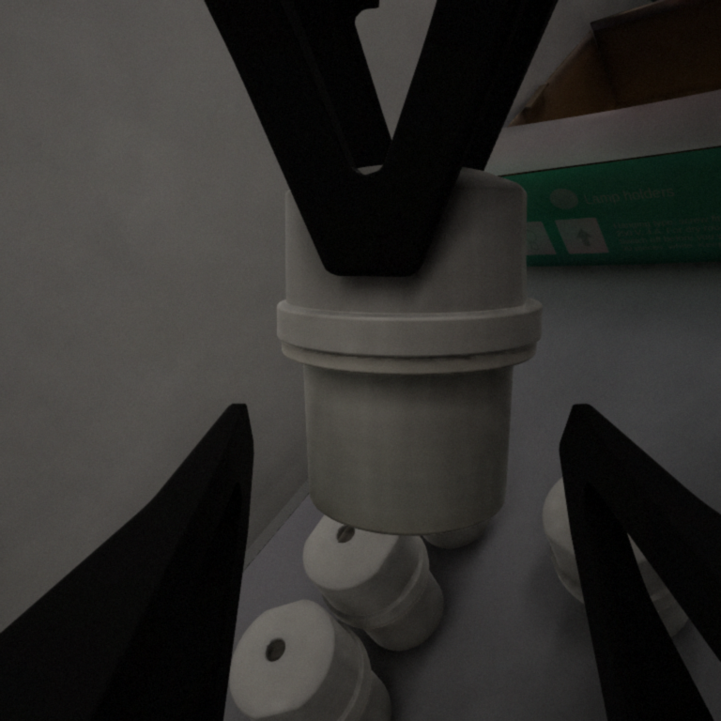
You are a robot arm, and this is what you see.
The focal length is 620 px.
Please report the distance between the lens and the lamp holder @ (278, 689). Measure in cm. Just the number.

22.2

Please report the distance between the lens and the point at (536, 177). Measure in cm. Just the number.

40.1

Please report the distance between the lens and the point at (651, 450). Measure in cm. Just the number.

30.1

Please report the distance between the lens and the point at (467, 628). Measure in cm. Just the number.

27.5

